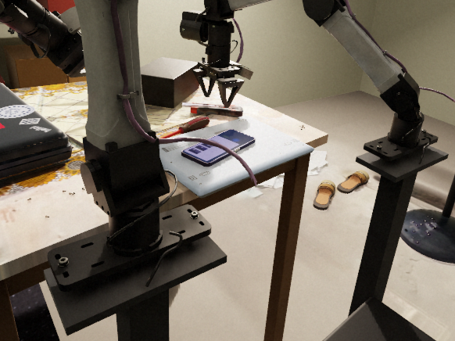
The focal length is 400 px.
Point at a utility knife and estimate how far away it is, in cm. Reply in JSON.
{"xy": [211, 108], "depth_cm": 105.8}
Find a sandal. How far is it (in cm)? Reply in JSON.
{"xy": [358, 179], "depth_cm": 259.2}
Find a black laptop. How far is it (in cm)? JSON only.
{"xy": [49, 159], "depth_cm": 76.1}
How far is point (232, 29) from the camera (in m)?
0.967
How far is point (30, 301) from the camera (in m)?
1.094
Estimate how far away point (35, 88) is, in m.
1.139
